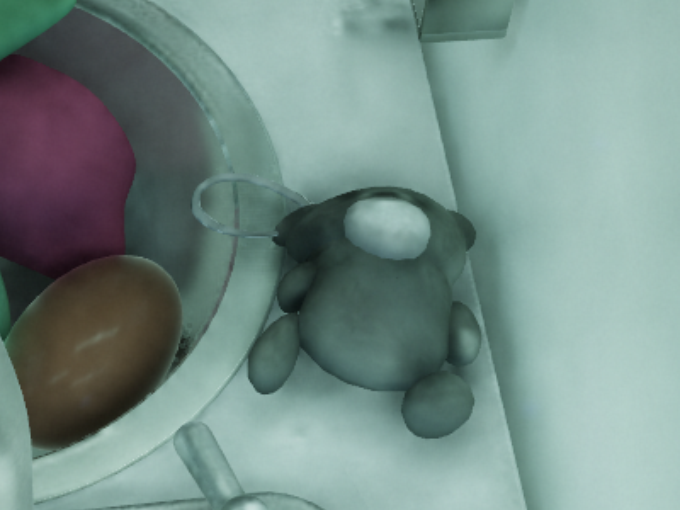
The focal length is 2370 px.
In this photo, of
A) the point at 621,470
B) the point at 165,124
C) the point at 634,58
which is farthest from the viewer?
the point at 165,124

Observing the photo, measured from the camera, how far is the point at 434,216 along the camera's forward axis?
54.2 centimetres

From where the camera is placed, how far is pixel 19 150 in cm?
57.6

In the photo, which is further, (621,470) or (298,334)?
(298,334)

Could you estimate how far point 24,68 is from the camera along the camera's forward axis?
590 millimetres

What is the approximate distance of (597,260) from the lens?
1.570ft

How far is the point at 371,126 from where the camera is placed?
593 mm

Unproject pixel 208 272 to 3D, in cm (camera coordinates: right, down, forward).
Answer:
(-3.3, 0.4, 59.2)

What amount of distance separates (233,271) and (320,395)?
0.04m

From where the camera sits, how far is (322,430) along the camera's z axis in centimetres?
54.2

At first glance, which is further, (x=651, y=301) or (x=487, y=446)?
(x=487, y=446)

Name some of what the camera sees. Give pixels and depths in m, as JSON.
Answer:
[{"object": "grey toy animal", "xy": [351, 250], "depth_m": 0.536}]

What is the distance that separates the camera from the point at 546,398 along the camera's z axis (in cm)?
52.9

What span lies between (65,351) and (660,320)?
0.537 feet

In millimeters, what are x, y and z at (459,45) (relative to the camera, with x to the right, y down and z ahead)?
(30, -52, 585)

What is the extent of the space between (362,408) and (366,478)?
1.8cm

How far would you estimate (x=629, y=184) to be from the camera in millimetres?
452

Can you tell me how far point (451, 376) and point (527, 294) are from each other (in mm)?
26
